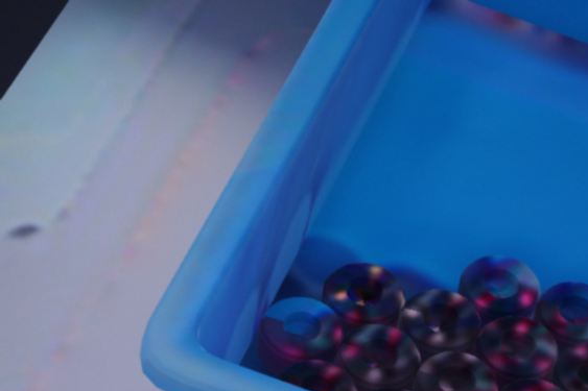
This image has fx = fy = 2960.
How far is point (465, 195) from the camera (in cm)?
132.0
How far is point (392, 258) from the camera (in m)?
1.290
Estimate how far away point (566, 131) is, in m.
1.354
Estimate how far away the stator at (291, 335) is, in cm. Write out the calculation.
Physical size: about 3.6 cm
Endpoints: (257, 342), (341, 325)
Apparent size = sqrt((341 - 257)^2 + (342 - 325)^2) = 86 px
Distance = focal length * physical size / apparent size = 2960 * 3.6 / 86 = 123.9 cm
